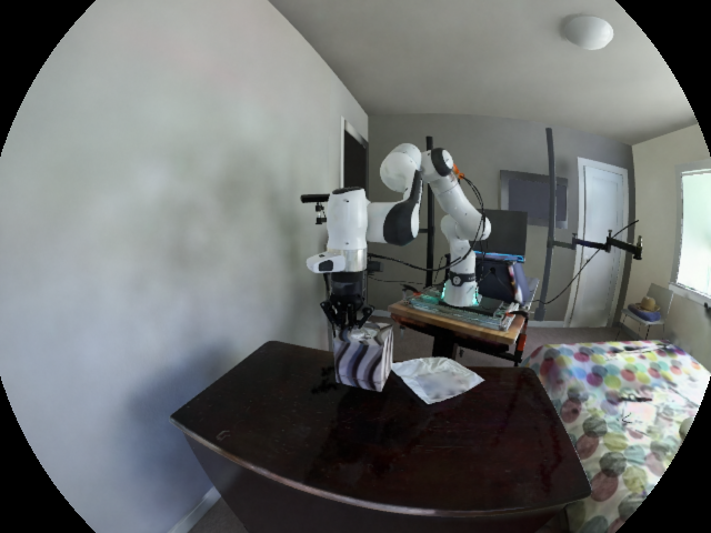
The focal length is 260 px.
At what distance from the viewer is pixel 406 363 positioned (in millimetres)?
731

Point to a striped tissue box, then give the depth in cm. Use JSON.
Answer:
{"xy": [362, 359], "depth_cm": 54.2}

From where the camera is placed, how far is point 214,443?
1.263ft

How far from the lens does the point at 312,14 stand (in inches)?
38.70

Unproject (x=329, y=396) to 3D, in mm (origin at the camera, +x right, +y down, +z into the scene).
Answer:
(-66, 328, 585)

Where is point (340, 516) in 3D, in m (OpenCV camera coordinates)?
(-0.030, 0.508, 0.342)

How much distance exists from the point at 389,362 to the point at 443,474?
312 millimetres

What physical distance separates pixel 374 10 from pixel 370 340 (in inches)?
66.97

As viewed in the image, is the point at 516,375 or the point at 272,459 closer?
the point at 272,459

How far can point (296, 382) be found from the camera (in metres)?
0.64

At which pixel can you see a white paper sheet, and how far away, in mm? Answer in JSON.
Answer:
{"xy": [434, 384], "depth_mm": 624}

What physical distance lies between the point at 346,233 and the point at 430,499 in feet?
1.73

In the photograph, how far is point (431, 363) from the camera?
2.373ft

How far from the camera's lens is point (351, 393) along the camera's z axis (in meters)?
0.60

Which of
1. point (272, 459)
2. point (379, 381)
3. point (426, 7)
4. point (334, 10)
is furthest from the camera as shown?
point (334, 10)

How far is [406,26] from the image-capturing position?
1.08 meters

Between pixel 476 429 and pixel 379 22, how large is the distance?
1976 millimetres

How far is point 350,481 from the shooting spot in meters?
0.34

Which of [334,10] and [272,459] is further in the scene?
[334,10]
